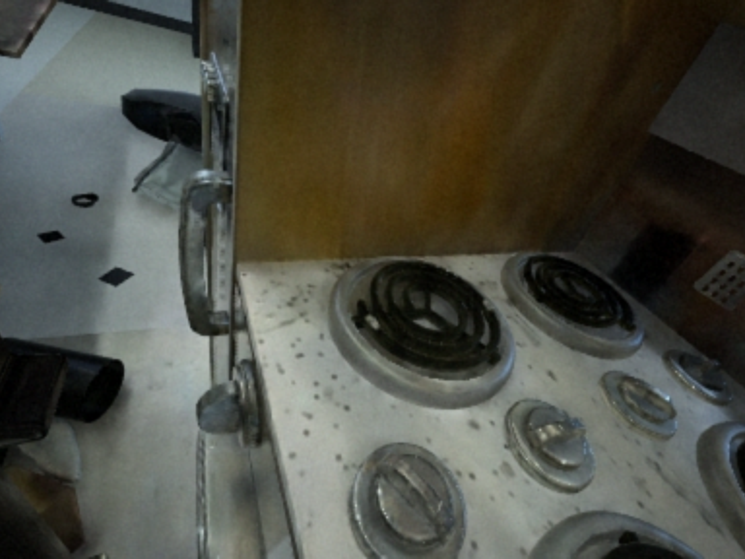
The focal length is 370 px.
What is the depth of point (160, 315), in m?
0.867
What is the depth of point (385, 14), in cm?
19.4
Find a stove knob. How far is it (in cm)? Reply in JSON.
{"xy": [561, 441], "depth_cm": 20.0}
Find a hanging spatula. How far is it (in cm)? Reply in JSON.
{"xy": [738, 295], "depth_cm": 27.2}
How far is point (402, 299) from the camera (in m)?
0.248
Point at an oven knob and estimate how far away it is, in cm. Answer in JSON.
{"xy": [224, 408], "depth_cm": 21.4}
